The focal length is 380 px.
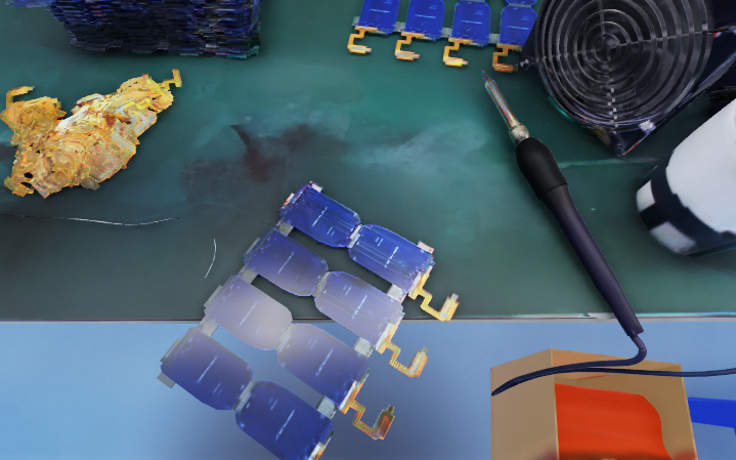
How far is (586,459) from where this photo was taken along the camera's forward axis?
60.4cm

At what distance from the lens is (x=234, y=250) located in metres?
0.269

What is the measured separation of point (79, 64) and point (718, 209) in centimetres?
49.2

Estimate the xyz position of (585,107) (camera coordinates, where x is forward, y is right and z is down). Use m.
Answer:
(0.311, 0.163, -0.091)

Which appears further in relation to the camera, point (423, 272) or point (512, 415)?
point (512, 415)

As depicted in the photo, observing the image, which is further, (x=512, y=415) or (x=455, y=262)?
(x=512, y=415)

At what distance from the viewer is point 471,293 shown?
262mm

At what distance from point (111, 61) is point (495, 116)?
337mm

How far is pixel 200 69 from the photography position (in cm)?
34.3

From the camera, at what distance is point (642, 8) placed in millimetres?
248

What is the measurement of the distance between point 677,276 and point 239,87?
362 mm

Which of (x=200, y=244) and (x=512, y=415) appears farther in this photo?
(x=512, y=415)

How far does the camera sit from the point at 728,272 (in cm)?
27.6

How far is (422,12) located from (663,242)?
0.911 ft

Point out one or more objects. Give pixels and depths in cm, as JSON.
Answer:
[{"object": "black soldering iron", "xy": [533, 158], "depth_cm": 28.5}]

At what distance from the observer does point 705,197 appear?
0.243 metres

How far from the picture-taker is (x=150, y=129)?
0.313 metres

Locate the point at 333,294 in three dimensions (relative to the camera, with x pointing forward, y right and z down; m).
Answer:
(0.254, -0.025, 0.044)
